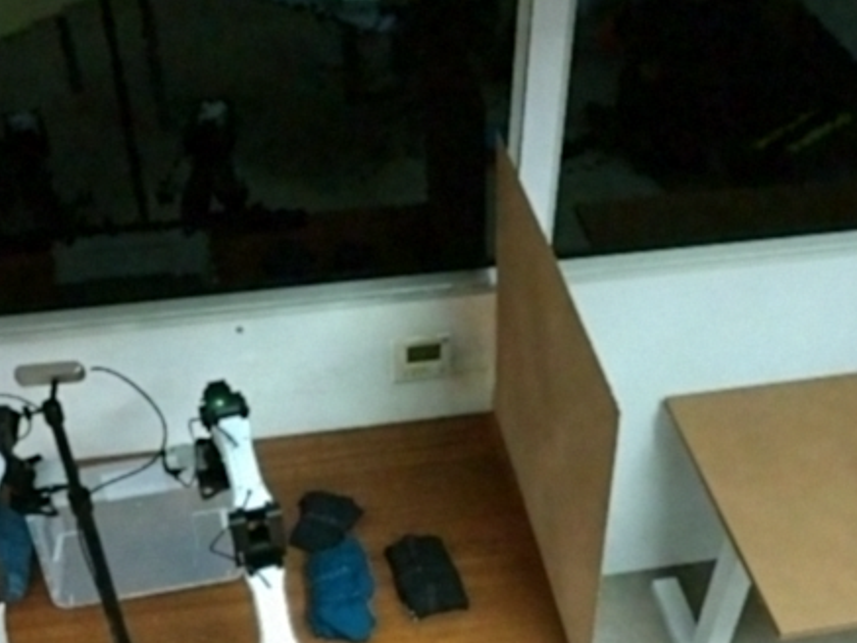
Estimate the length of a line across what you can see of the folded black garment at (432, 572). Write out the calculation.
Real size ~ 13.3 cm
Endpoints: (394, 587), (454, 565)
Size in the image = sqrt((454 - 394)**2 + (587 - 565)**2) = 64 px
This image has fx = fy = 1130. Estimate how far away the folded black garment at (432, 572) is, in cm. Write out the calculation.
Depth = focal length * real size / size in the image = 1130 * 13.3 / 64 = 234.8 cm
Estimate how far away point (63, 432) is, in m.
1.480
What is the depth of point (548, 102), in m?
2.209
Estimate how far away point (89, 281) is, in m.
2.335
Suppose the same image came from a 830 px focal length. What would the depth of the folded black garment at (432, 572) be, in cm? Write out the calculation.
Depth = focal length * real size / size in the image = 830 * 13.3 / 64 = 172.5 cm
